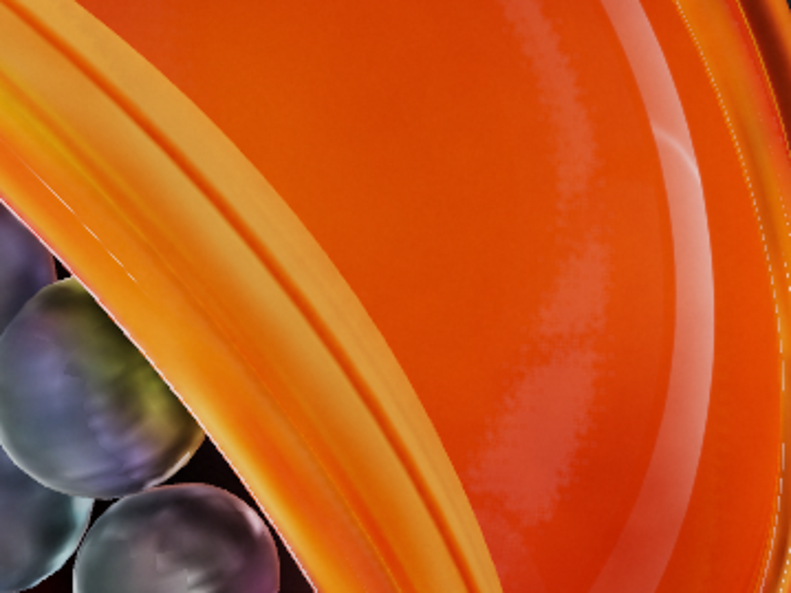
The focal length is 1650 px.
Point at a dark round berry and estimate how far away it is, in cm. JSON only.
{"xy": [206, 572], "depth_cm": 13.0}
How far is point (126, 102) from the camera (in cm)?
8.8
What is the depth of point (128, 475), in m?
0.13
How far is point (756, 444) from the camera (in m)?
0.15
